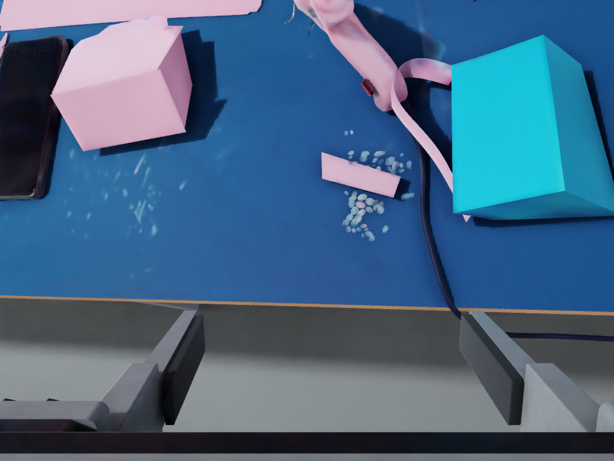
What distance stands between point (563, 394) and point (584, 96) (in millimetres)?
298

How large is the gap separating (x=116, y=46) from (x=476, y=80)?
0.984ft

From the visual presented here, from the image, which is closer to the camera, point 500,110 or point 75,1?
point 500,110

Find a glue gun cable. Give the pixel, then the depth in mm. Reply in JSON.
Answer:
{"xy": [416, 142], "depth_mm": 394}

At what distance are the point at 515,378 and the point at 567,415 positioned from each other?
2.3cm

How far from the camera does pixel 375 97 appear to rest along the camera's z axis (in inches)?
15.95

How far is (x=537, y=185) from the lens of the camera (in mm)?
321

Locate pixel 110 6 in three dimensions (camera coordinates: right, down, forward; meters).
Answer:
(-0.190, -0.216, 0.528)

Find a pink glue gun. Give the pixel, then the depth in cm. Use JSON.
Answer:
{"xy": [379, 86], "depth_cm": 39.1}

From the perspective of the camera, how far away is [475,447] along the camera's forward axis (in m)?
0.080

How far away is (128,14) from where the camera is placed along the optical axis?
51.9 cm

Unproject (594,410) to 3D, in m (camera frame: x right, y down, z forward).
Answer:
(0.058, 0.036, 0.110)

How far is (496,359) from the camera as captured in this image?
0.469ft

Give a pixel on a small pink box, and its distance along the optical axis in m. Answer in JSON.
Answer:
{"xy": [147, 64], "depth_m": 0.438}

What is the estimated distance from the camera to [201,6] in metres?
0.494

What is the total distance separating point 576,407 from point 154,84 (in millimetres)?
394

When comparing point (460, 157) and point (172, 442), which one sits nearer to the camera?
point (172, 442)

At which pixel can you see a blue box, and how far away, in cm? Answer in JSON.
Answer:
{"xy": [508, 158], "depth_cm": 33.6}

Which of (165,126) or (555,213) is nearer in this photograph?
(555,213)

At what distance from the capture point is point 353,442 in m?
0.081

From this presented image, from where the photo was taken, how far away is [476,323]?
167mm

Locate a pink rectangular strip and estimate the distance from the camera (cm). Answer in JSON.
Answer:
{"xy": [360, 180], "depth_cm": 40.2}
